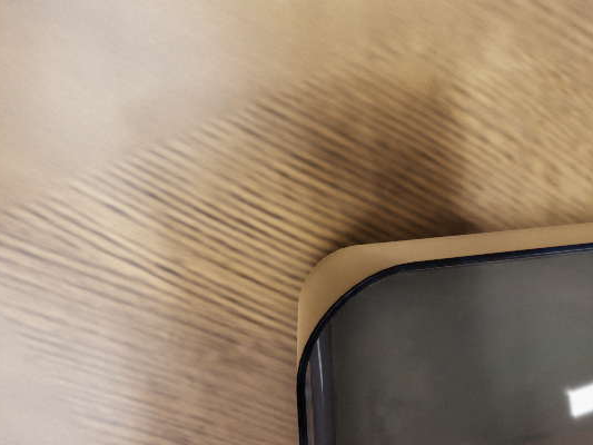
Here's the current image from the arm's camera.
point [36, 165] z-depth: 12.9 centimetres.
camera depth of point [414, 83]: 13.7 centimetres.
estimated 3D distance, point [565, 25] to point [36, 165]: 13.6 centimetres.
